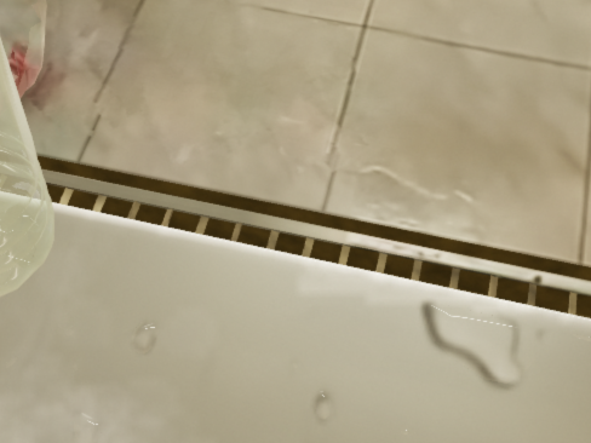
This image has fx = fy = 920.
**Not the pixel distance, the real one: how far is point 16,52 from point 21,86?
A. 0.2 feet
B. 0.1 feet**
A

**How far into the scene is point 21,86, counting from the camera?
A. 2.7 feet
B. 4.9 feet**
B

**In the actual world, point 5,15 is how far from point 34,62?**
0.3 feet

**Distance, point 40,56 to point 18,15?
A. 0.3 feet
B. 0.6 feet
C. 0.4 feet**
A

**Can you tell how far point 16,52 is from the camera?
A. 2.2 feet
B. 4.8 feet**
B

**Camera distance of point 18,15?
A. 2.7 feet
B. 14.9 feet
C. 8.5 feet
D. 4.8 feet**
D

**What's the camera's distance to point 34,62?
A. 1.6 feet
B. 5.0 feet
C. 2.8 feet
D. 8.7 feet**
B

